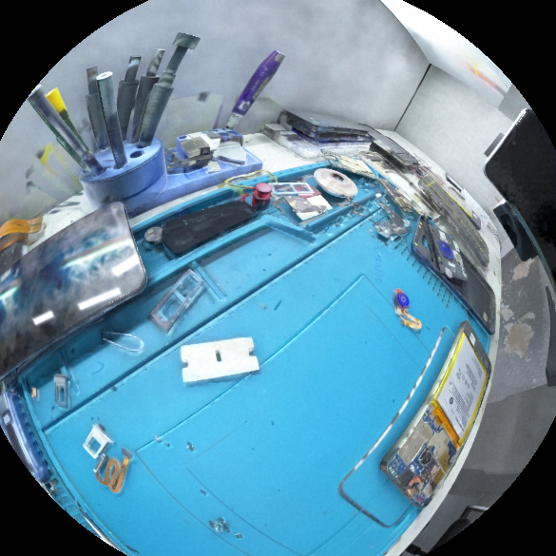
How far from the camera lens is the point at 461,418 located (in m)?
0.099

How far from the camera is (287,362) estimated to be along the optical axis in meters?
0.114

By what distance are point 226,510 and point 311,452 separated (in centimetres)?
5.9

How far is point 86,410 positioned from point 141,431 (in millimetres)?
38

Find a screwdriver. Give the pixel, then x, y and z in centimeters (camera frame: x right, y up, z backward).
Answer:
(110,108), at (-8.4, 8.7, -6.0)

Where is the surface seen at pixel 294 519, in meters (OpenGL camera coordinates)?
(0.010, -0.134, -0.063)

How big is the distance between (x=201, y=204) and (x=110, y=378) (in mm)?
135

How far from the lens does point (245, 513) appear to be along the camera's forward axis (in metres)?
0.062

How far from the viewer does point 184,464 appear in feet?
0.235

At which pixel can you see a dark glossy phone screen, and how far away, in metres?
[47,298], 0.074 metres

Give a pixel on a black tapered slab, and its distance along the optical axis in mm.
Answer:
(238, 214), 150 mm

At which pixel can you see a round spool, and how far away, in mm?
[337, 182], 184 mm

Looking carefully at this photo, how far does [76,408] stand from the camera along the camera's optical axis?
6.4 cm

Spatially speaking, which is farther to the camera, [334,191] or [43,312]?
[334,191]

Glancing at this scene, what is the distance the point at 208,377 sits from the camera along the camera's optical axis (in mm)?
97

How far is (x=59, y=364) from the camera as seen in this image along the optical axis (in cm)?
7.4

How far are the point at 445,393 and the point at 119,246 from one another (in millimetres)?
244

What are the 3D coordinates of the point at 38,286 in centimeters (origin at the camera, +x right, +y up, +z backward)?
(-15.1, -0.4, -7.3)

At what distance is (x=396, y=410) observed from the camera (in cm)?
10.9

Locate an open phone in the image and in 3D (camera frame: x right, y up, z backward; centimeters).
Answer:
[432,431], at (11.0, -10.7, -9.4)

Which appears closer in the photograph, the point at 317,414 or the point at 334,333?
the point at 317,414
